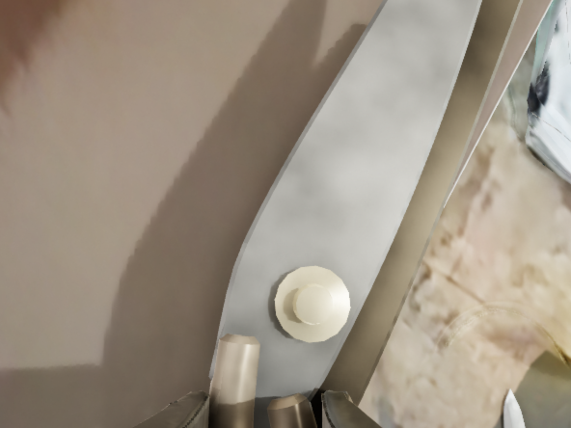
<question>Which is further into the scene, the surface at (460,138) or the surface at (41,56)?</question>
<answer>That would be the surface at (41,56).</answer>
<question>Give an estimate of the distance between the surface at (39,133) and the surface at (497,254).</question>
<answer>Close to 27.6 centimetres.</answer>
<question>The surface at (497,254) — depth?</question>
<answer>I'd estimate 31.3 centimetres.</answer>
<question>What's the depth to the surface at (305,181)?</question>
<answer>The depth is 9.9 centimetres.</answer>
